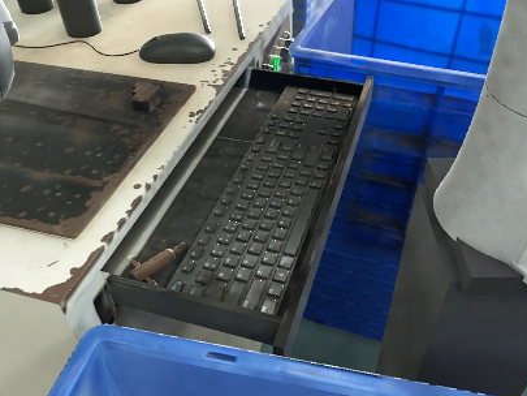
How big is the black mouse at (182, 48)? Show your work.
Physical span ≈ 11.8 cm
Endpoints: (140, 48), (216, 48)
Apparent span = 216 - 140 = 76 px
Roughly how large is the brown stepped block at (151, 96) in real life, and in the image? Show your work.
Physical span ≈ 3.9 cm
Endpoints: (132, 95), (162, 98)
Apparent span = sqrt((162 - 132)^2 + (98 - 95)^2) = 30 px
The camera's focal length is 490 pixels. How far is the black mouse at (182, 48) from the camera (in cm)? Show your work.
Distance = focal length * physical span / apparent span = 490 * 11.8 / 76 = 76.1 cm
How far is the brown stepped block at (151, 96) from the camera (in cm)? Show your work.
Distance = focal length * physical span / apparent span = 490 * 3.9 / 30 = 63.7 cm
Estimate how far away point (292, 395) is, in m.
0.422
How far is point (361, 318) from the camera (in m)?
1.291
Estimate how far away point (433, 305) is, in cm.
50.5
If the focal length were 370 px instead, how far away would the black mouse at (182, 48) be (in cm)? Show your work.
Distance = focal length * physical span / apparent span = 370 * 11.8 / 76 = 57.4 cm
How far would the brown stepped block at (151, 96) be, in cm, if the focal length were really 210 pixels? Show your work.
Distance = focal length * physical span / apparent span = 210 * 3.9 / 30 = 27.3 cm
